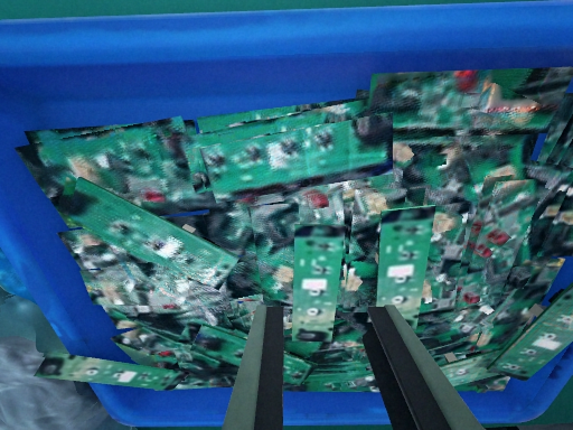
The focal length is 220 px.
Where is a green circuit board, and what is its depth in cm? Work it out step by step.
Position in the image: (318, 245)
Edge pixels: (293, 282), (339, 283)
Apparent size = sqrt((339 - 293)^2 + (283 - 282)^2) = 46 px
Actual size ≈ 2.6 cm
Distance from the camera = focal length * actual size / apparent size = 220 * 2.6 / 46 = 12.4 cm
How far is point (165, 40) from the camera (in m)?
0.076
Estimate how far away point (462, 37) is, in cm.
7.6
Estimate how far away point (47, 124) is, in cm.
11.5
